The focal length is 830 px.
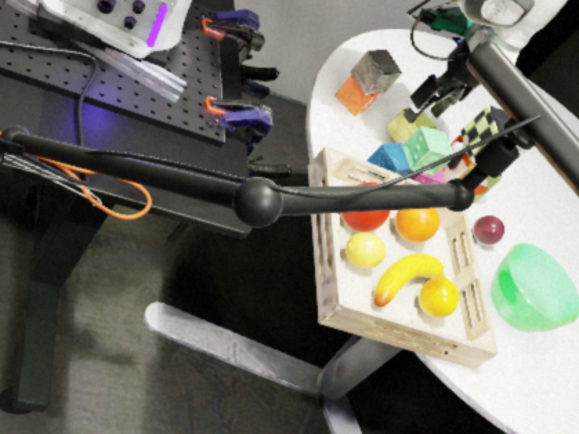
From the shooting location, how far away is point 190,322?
196.6 cm

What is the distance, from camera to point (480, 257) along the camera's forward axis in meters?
1.448

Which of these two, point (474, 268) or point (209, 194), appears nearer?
point (209, 194)

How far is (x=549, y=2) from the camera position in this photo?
127.6 cm

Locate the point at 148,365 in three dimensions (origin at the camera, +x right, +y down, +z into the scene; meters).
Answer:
(-0.315, 0.332, 1.856)

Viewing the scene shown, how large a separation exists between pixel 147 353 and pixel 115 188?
0.873m

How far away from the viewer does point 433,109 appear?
5.006 ft

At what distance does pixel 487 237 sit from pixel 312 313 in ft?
2.795

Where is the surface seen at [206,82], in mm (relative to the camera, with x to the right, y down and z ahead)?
(-128, -207, 1286)

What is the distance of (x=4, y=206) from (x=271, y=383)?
0.750 m

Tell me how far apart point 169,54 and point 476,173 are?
62.8cm

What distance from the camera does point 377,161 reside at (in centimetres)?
140.4

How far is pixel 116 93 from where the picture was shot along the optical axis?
1.165 metres

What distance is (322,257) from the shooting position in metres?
1.217

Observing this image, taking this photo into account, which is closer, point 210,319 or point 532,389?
point 532,389

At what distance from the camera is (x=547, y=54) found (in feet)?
8.799

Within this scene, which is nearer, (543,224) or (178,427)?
(543,224)

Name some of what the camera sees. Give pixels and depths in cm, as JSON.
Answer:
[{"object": "grey toy block", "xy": [382, 78], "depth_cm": 144.0}, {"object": "yellow fruit", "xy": [437, 292], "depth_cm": 124.1}, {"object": "orange toy block", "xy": [354, 98], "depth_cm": 148.5}, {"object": "yellow lemon", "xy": [373, 253], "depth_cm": 122.3}, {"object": "green bowl", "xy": [532, 281], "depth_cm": 143.1}, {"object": "yellow banana", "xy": [402, 275], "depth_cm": 124.2}]
